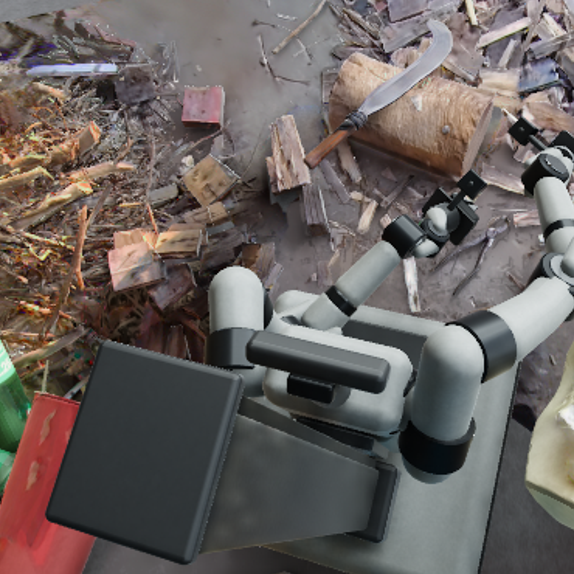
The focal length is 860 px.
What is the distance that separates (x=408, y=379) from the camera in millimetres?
1190

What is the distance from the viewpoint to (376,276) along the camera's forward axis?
1532 millimetres

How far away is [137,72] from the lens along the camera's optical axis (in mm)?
1969

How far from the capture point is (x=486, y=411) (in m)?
1.554

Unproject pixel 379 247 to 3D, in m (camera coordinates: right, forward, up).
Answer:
(0.164, 1.533, 0.071)

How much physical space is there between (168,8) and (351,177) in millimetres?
679

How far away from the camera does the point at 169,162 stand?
2.011 meters

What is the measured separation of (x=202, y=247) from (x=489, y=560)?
0.844 m

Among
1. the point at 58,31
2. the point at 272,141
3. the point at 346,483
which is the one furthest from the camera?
the point at 58,31

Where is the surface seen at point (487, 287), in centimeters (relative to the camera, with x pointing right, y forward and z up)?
(41.8, 180.7, -0.1)

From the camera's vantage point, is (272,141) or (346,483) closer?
(346,483)

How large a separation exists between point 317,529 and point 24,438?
2.967 ft

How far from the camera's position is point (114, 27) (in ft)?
7.093

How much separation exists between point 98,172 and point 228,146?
34.5 cm

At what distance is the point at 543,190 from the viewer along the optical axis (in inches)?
56.29

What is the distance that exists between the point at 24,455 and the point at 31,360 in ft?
0.715

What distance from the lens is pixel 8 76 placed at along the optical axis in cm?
211.1

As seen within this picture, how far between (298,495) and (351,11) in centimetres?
144.9

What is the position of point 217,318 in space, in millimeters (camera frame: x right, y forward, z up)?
(-102, 1278, -46)

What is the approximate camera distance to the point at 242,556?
5.830 ft

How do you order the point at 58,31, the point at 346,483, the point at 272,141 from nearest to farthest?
the point at 346,483 < the point at 272,141 < the point at 58,31

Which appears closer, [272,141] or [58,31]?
[272,141]
